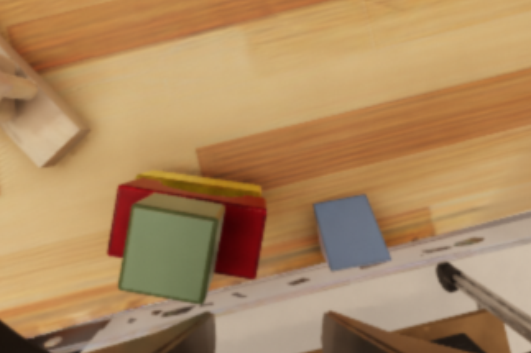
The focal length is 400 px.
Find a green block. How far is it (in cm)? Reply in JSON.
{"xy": [184, 252], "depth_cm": 13.2}
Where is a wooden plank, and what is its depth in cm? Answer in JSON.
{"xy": [50, 115], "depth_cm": 20.5}
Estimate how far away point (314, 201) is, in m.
0.221
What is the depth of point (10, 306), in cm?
22.1
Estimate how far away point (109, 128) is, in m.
0.220
